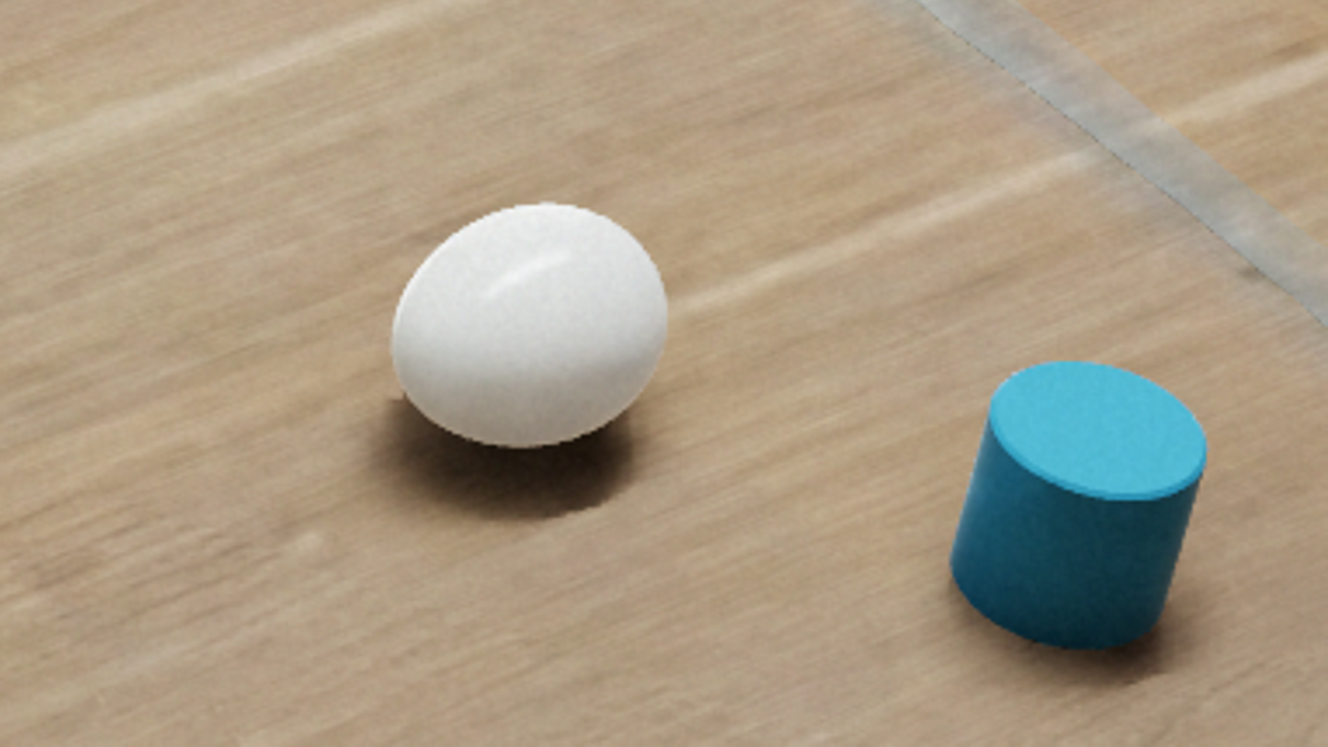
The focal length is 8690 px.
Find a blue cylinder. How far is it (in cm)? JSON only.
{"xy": [1100, 533], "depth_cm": 166.6}
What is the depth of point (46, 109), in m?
1.776
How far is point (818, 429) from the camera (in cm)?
172.9
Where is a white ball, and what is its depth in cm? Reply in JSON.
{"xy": [488, 321], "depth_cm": 167.5}
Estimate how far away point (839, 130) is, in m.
1.816
